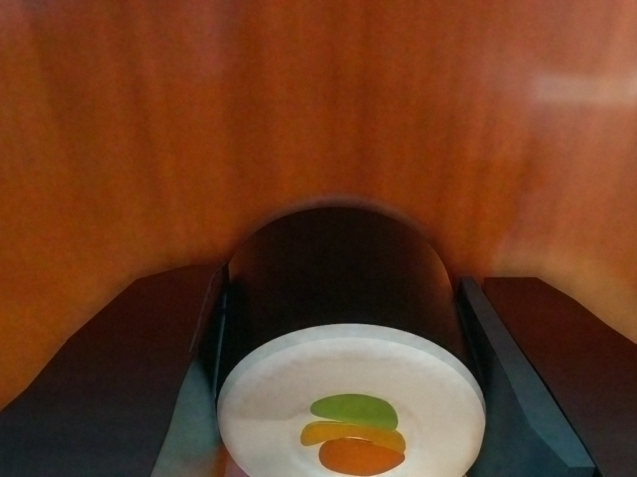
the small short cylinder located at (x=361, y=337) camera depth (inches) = 2.4
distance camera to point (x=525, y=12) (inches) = 2.7
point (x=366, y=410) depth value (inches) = 2.6
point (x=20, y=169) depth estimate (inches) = 3.2
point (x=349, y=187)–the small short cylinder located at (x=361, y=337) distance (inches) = 1.1
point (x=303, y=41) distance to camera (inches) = 2.8
